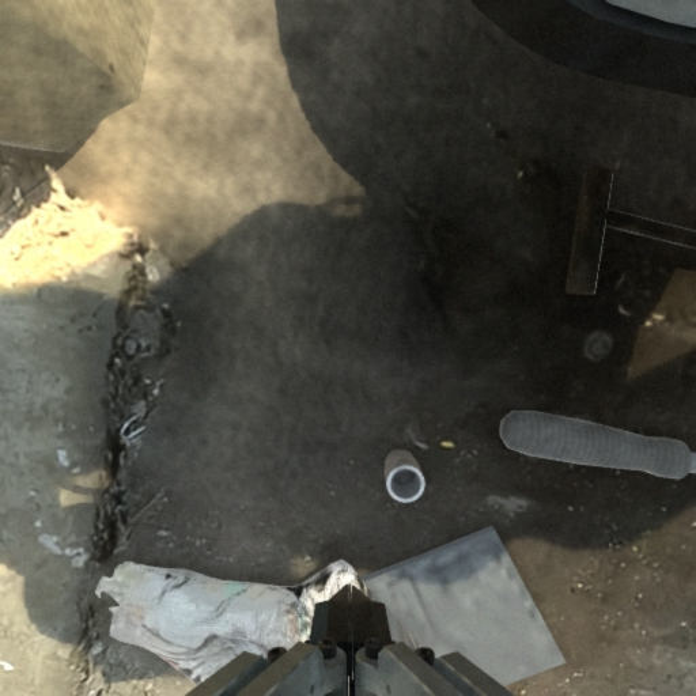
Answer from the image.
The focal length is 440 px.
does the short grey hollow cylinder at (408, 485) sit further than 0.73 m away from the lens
no
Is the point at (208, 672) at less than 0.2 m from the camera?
no
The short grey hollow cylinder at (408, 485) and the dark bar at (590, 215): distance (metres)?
approx. 0.232 m
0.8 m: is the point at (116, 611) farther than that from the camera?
no
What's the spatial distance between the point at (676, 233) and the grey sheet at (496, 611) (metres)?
approx. 0.312 m
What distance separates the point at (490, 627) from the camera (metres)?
approx. 0.345 m
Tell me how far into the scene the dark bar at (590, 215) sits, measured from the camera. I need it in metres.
approx. 0.304 m
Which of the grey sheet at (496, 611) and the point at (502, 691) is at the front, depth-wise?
the point at (502, 691)
